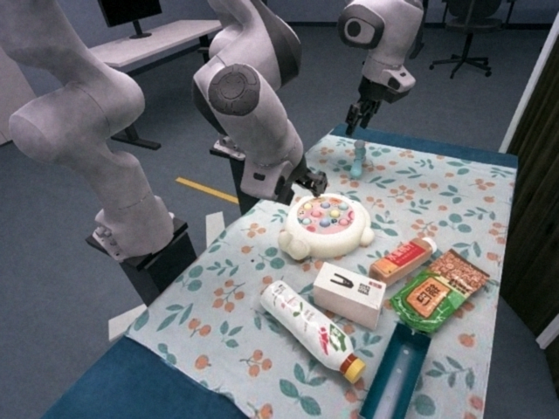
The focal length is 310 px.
The z-distance from the camera to the white drink bottle at (315, 329) is 53.5 centimeters.
In camera coordinates, the brown drink bottle at (417, 257) has a depth of 65.3 centimeters.
Of the pair point (486, 191) and the white box at (350, 287), the one farther out is point (486, 191).
Judging by eye, the light blue toy mallet at (361, 157) is 97.8 centimeters from the camera.
Of point (382, 212) and the dark teal case at (395, 389), the one with the larger depth is point (382, 212).
In camera coordinates, point (205, 101) has a depth of 45.2 centimeters.
